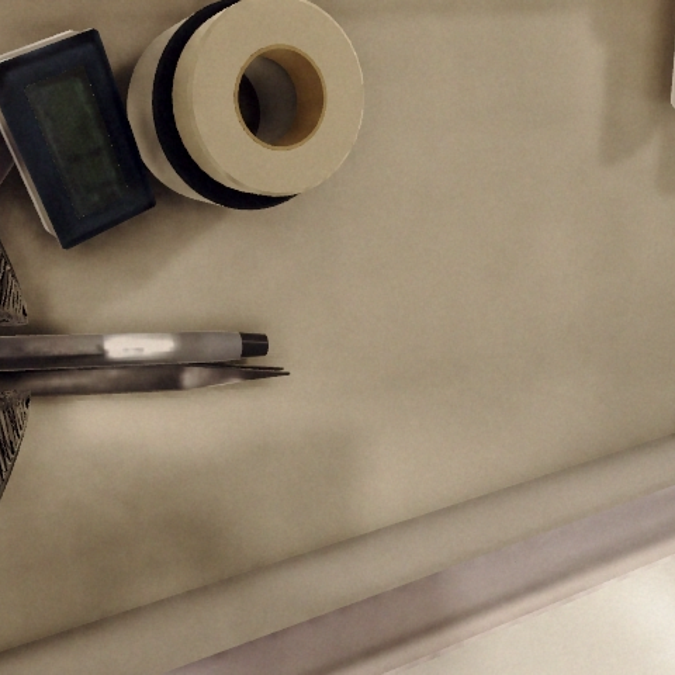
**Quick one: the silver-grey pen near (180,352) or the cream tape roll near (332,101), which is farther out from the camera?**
The silver-grey pen.

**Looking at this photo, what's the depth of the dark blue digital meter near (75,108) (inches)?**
7.0 inches.

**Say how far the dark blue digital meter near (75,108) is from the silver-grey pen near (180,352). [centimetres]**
8.0 centimetres.

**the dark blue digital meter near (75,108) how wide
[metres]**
0.033 metres.

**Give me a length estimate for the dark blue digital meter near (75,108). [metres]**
0.050 metres.

